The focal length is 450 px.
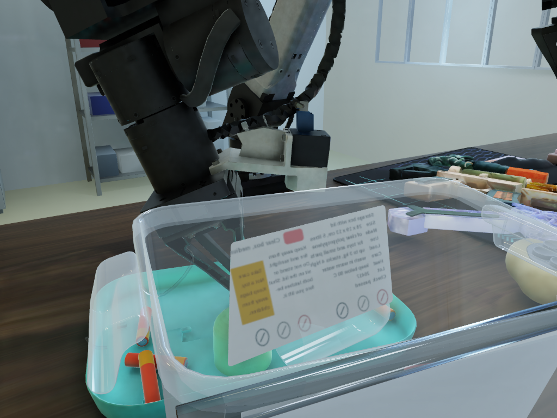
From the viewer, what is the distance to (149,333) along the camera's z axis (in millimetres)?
350

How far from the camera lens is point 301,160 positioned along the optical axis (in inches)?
13.49

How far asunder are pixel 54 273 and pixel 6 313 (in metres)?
0.073

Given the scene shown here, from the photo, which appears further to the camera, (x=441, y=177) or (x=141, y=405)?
(x=441, y=177)

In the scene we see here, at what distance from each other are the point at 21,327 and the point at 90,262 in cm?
12.0

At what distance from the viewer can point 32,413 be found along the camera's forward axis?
11.22 inches

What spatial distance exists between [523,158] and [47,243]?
86.7 cm

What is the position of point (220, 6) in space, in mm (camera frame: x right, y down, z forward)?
(-36, -125, 276)

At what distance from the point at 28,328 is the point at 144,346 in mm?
108

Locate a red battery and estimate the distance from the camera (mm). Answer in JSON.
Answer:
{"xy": [152, 389], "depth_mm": 281}

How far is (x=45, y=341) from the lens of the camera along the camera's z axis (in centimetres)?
35.5

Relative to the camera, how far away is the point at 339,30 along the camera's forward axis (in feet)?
1.108

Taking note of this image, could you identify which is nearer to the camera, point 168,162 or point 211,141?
point 168,162

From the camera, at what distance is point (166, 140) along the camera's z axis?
0.317m

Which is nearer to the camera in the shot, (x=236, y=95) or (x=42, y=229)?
(x=42, y=229)

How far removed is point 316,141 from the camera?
338mm

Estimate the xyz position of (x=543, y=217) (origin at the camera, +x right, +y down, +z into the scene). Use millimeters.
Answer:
(295, 10, 499)

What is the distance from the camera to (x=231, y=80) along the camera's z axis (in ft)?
0.980
